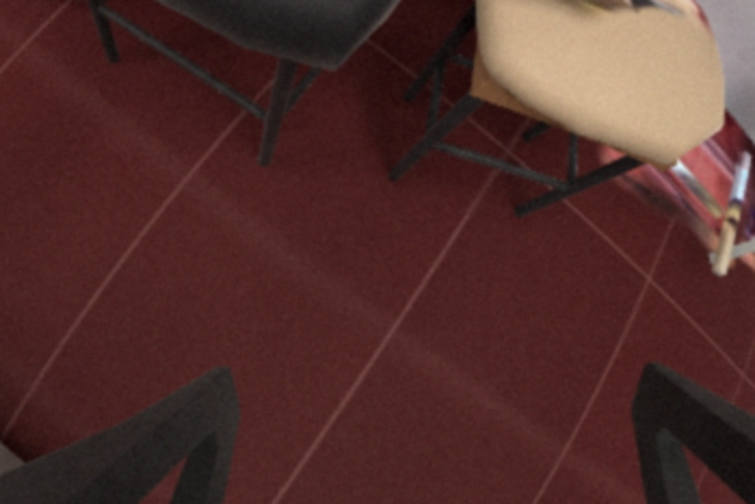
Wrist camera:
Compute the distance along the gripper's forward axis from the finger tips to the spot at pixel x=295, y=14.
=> about 36.3 centimeters
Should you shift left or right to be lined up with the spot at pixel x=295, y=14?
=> left
